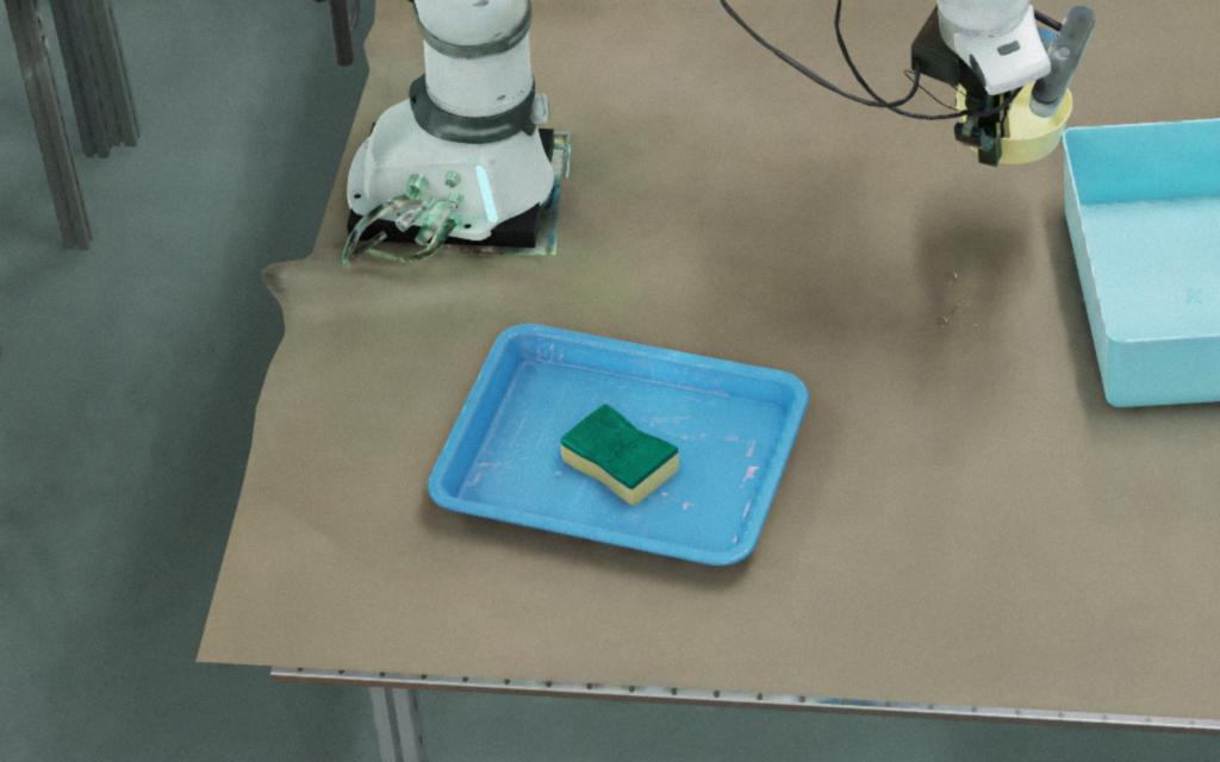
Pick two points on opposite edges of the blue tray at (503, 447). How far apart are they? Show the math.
Real size ~ 33.0 cm
Edges: (463, 408), (781, 475)
Apparent size = sqrt((781 - 463)**2 + (475 - 408)**2) = 325 px
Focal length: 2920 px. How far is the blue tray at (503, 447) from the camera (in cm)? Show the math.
Distance from the camera = focal length * real size / apparent size = 2920 * 33.0 / 325 = 296.5 cm
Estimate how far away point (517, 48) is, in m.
3.011
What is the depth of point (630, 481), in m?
2.844
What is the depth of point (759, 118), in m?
3.272
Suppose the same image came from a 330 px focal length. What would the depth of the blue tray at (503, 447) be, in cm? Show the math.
Distance from the camera = focal length * real size / apparent size = 330 * 33.0 / 325 = 33.5 cm
